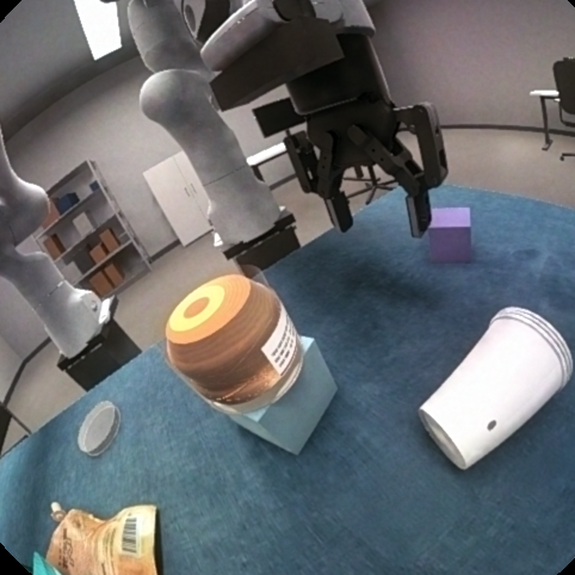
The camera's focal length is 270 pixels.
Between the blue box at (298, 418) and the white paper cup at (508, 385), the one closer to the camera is the white paper cup.
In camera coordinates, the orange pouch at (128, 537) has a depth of 5 inches.
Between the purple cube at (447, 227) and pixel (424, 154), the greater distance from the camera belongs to the purple cube at (447, 227).
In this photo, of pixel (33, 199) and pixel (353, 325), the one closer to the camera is pixel (353, 325).
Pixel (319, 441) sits 7 inches from the camera.
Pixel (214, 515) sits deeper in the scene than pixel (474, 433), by 2 inches.
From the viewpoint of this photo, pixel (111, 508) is 7 inches away.
